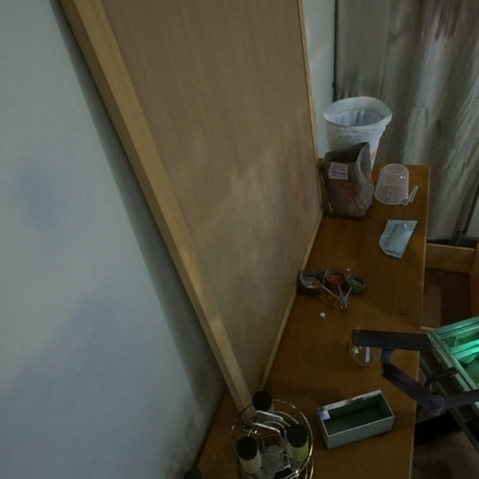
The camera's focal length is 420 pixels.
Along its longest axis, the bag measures 0.27 m.
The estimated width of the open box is 0.10 m.
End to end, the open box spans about 0.18 m.
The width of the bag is 0.19 m.
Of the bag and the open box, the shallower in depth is the open box.
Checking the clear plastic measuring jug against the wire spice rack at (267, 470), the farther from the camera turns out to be the clear plastic measuring jug.
